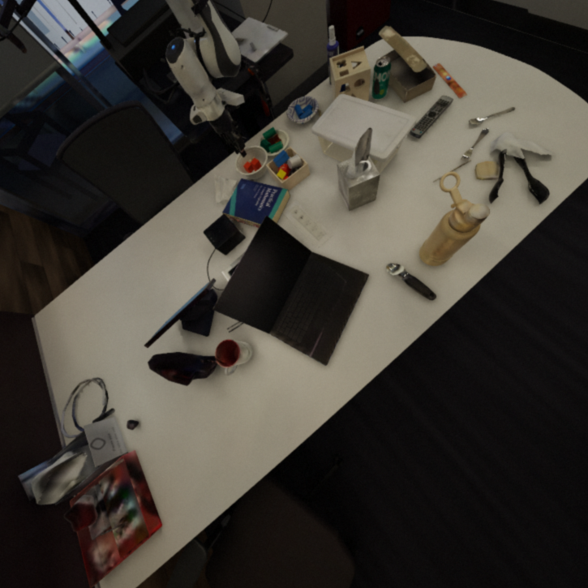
the chair at (137, 147)-the white power strip at (315, 226) closer to camera ... white power strip
depth order the spot at (15, 401) vs the spot at (208, 21) - farther ... spot at (15, 401)
the spot at (355, 298) depth (from camera) (mm) ... 728
